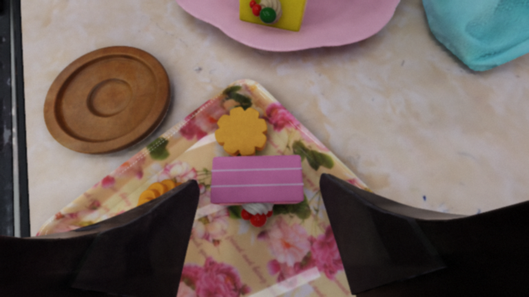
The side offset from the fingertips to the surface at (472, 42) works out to 21.0 cm to the right.
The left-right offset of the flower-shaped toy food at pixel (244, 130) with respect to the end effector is 1.1 cm to the left.
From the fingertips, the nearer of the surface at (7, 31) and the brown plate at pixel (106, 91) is the brown plate at pixel (106, 91).
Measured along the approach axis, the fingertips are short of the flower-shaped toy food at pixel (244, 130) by 4.9 cm.
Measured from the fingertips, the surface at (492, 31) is 25.9 cm away.
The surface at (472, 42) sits 20.2 cm from the camera.
